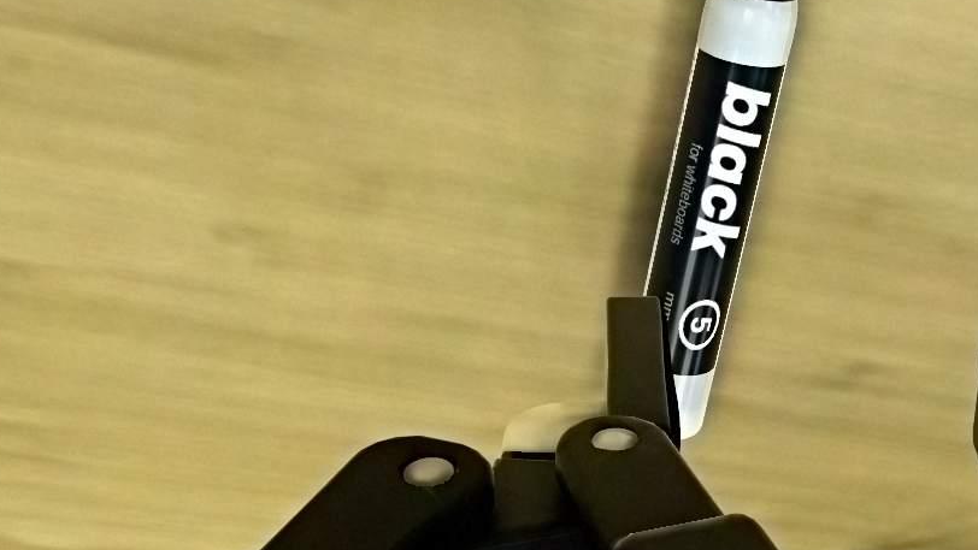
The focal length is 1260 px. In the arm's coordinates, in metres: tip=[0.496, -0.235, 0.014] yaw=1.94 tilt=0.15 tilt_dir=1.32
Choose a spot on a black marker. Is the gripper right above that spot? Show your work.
Black marker: pixel (725, 74)
Spot straight below the gripper: (714, 166)
Error right in the picture ≈ 0.001 m
Error up in the picture ≈ 0.018 m
Picture right, in the arm's axes = (cos(yaw), sin(yaw)) = (cos(1.94), sin(1.94)) = (-0.361, 0.933)
Picture up, in the arm's axes = (-sin(yaw), cos(yaw)) = (-0.933, -0.361)
Move = error right × picture right + error up × picture up = 0.001 × (-0.361, 0.933) + 0.018 × (-0.933, -0.361) = (-0.017, -0.006) m
New position = tip + move = (0.496, -0.235) + (-0.017, -0.006) = (0.479, -0.241) m
Length of the move = √((-0.017)² + (-0.006)²) = 0.018 m
Lined up (within 0.02 m)? 0.018 < 0.02, so yes
